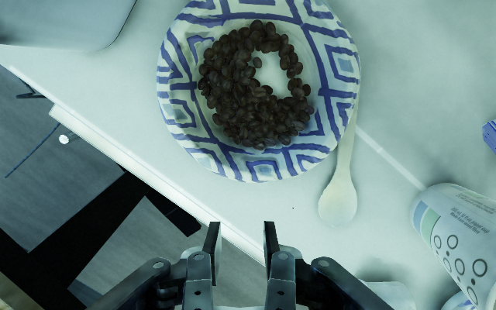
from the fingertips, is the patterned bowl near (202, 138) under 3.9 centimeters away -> No.
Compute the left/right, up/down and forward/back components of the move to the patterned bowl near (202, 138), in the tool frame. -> Left by 3.4 centimeters, then up by 5.4 centimeters, then forward by 5.7 centimeters.
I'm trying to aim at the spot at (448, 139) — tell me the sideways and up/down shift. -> Right by 18.7 centimeters, then up by 4.9 centimeters.
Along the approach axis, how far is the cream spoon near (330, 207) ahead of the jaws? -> 8.1 centimeters.
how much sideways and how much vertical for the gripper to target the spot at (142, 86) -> Left by 8.9 centimeters, then up by 9.6 centimeters.
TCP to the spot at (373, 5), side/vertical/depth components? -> Right by 10.4 centimeters, then up by 15.9 centimeters, then forward by 7.8 centimeters.
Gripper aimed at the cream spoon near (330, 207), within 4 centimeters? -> No.
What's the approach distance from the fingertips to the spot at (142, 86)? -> 8.2 centimeters.
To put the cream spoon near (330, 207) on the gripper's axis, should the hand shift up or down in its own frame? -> Down.
